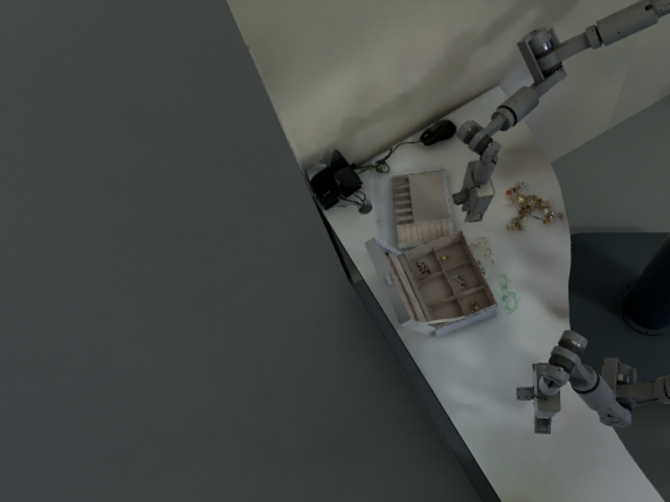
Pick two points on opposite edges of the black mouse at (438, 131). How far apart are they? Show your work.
Real size ≈ 11.0 cm
Edge pixels: (420, 138), (456, 125)
Size in the image = sqrt((456 - 420)^2 + (138 - 125)^2) = 38 px
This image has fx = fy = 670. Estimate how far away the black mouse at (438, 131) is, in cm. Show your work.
Depth = focal length * real size / size in the image = 670 * 11.0 / 38 = 193.9 cm
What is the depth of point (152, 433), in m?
2.530
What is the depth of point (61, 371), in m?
2.694
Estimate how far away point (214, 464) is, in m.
2.445
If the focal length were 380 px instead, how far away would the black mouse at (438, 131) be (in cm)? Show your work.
Depth = focal length * real size / size in the image = 380 * 11.0 / 38 = 110.0 cm
